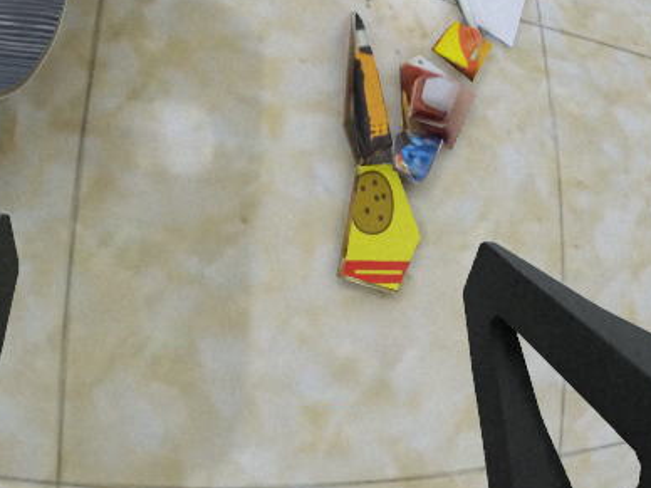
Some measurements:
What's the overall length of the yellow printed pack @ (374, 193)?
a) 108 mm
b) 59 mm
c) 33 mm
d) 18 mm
a
